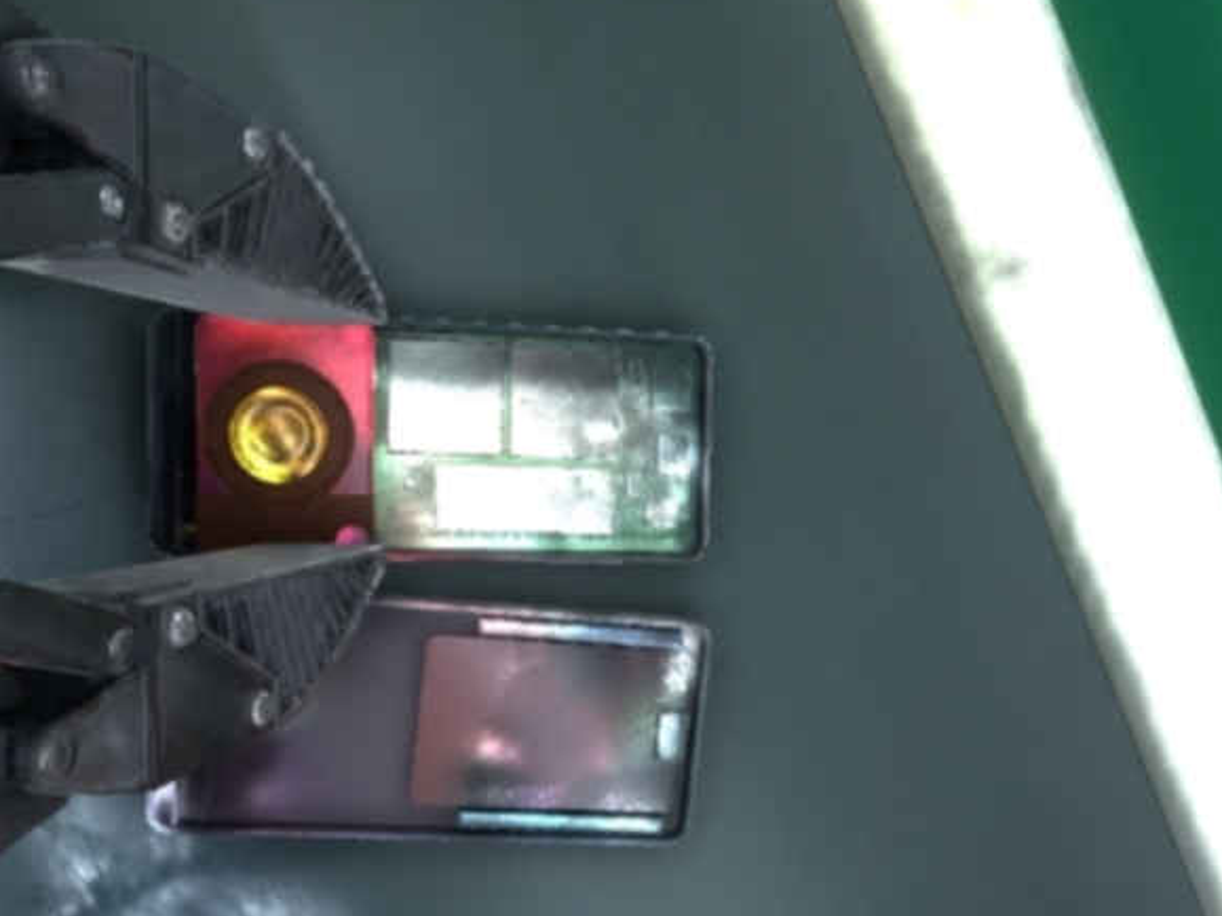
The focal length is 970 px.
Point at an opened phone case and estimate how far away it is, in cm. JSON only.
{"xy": [551, 446], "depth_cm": 20.6}
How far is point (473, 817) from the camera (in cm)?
20.6
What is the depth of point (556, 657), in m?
0.209
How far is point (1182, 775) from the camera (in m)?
0.249
